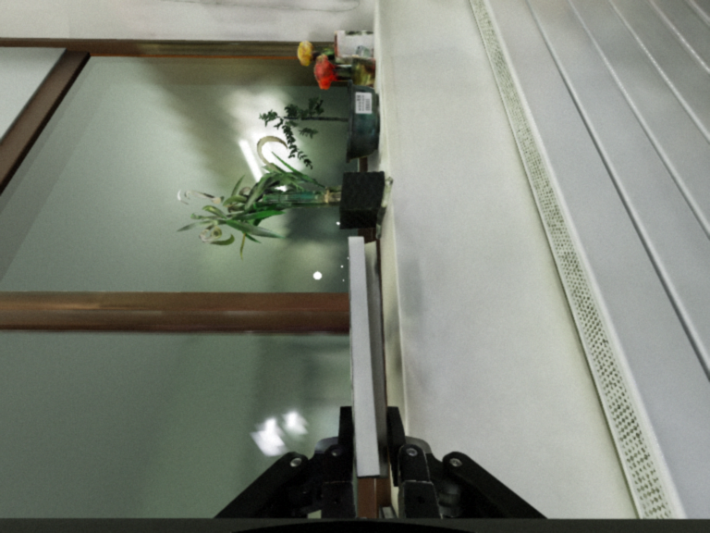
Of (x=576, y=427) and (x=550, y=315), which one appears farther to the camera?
(x=550, y=315)

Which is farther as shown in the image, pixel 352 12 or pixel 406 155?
pixel 352 12

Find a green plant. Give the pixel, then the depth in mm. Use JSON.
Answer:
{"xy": [362, 117], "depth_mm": 483}

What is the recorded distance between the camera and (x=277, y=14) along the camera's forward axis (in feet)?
2.277

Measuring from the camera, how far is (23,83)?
26.88 inches

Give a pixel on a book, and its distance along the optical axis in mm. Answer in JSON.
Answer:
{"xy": [361, 363], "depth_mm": 146}

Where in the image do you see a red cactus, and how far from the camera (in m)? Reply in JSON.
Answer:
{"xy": [364, 72], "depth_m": 0.615}

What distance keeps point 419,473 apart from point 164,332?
523 mm

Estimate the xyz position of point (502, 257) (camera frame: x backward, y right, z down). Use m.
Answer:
(-0.335, 0.173, -0.010)

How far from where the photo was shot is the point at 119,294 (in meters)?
0.420

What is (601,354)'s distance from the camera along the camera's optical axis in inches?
10.51

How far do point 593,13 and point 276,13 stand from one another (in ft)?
2.146

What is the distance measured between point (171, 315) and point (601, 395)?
0.539 meters

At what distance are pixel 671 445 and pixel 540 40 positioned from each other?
540 millimetres

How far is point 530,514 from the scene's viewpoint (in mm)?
102

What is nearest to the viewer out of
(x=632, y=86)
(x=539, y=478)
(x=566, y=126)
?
(x=539, y=478)

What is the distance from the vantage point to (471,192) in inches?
14.73

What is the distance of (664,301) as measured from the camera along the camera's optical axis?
265 millimetres

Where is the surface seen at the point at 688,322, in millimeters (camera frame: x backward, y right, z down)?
(-258, 301, 51)

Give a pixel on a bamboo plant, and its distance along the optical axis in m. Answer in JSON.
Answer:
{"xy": [360, 214], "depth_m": 0.434}

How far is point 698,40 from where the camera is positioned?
44.9cm
